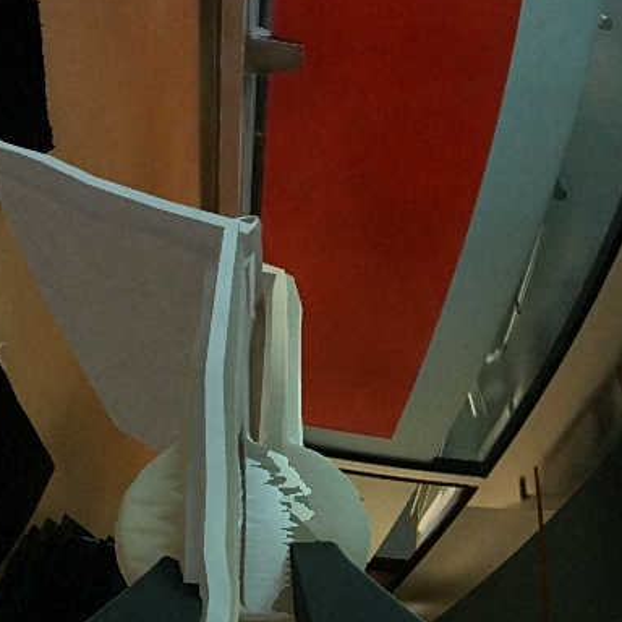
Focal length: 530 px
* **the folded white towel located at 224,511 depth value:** 6.4 cm
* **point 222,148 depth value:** 67.3 cm
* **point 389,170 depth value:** 70.3 cm
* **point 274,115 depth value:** 66.8 cm
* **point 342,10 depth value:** 56.3 cm
